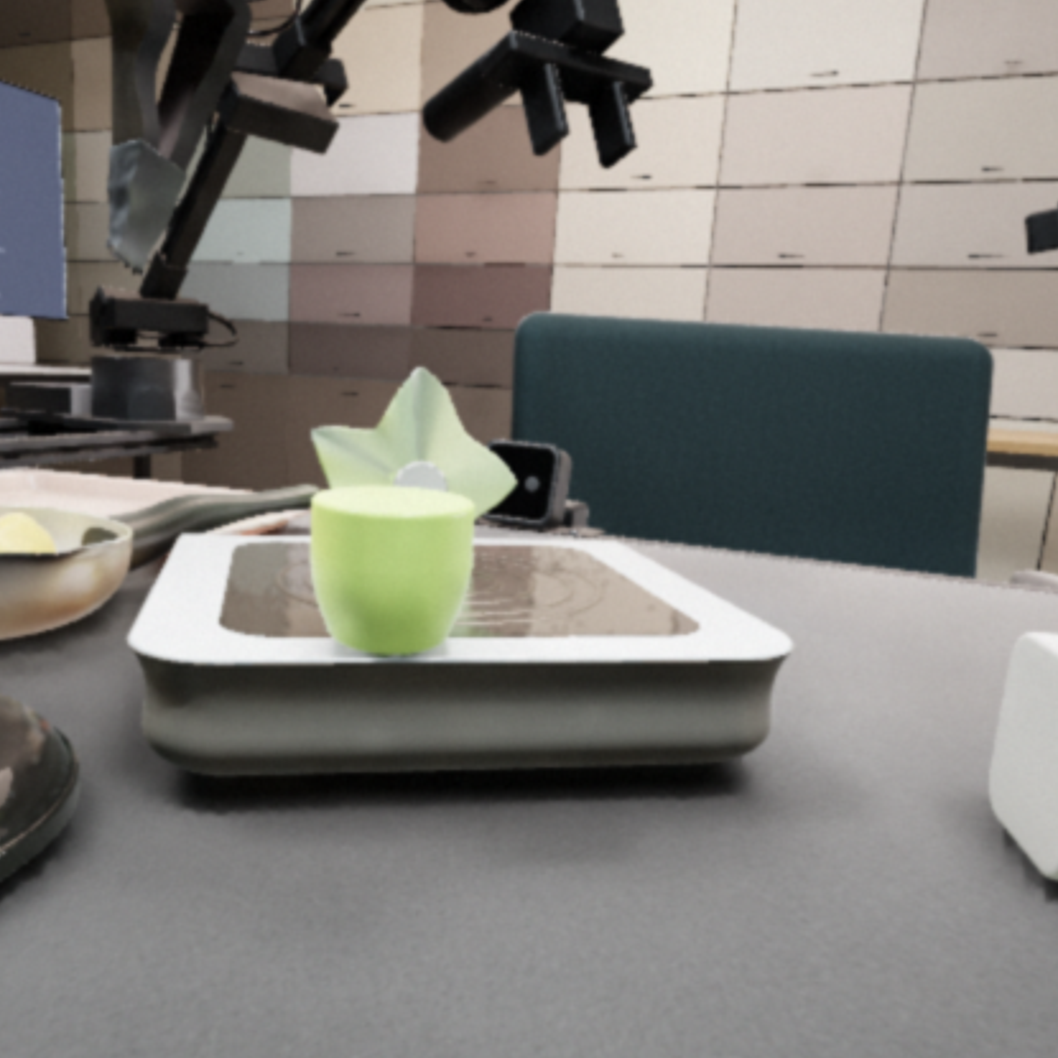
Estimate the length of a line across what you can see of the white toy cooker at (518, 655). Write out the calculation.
Physical span ≈ 13.7 cm
Edges: (137, 655), (787, 655)
Span in pixels = 787 − 137 = 650 px
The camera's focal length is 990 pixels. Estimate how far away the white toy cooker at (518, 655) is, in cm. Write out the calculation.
Distance = focal length × physical span / span in pixels = 990 × 13.7 / 650 = 20.9 cm
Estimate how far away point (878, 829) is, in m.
0.215
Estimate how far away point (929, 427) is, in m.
1.021
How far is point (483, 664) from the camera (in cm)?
20.4
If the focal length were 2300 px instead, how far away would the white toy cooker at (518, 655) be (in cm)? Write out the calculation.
Distance = focal length × physical span / span in pixels = 2300 × 13.7 / 650 = 48.5 cm
